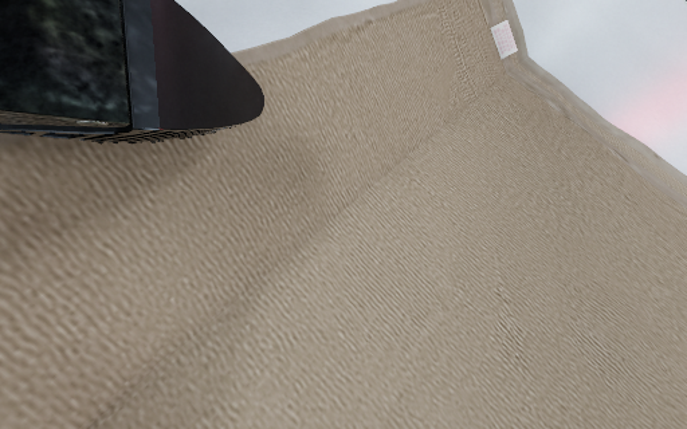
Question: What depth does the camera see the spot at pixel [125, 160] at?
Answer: Approx. 9.7 centimetres

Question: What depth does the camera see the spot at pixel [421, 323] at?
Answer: Approx. 13.3 centimetres

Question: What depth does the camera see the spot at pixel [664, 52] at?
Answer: Approx. 39.2 centimetres

